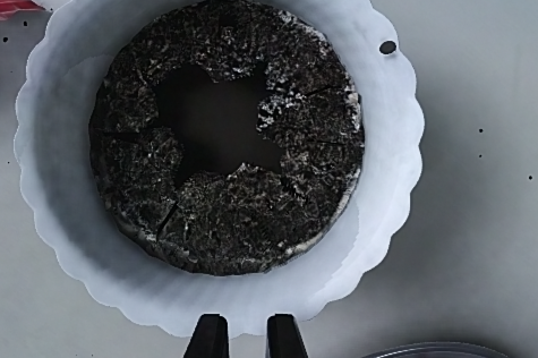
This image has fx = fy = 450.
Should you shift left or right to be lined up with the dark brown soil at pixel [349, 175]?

right

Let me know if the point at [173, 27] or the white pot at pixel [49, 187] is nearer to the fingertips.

the white pot

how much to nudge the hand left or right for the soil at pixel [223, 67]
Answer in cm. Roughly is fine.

1 cm to the left

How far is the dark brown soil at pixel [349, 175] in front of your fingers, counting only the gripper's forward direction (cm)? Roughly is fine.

~6 cm

